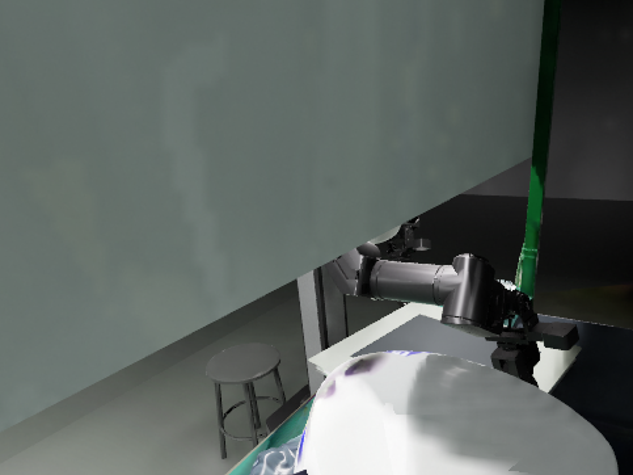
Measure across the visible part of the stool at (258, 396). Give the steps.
Physical size ~ 27.1 cm
Endpoints: (216, 404), (284, 392)
Size in the image = sqrt((284 - 216)**2 + (404 - 392)**2) = 69 px
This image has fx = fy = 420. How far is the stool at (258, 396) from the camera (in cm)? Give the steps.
Distance from the camera = focal length * physical size / size in the image = 420 * 27.1 / 69 = 165.0 cm
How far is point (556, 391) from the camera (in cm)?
101.1
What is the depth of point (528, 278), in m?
1.484
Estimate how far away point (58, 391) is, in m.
0.220
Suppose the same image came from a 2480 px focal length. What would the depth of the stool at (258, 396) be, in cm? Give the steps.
Distance from the camera = focal length * physical size / size in the image = 2480 * 27.1 / 69 = 974.0 cm
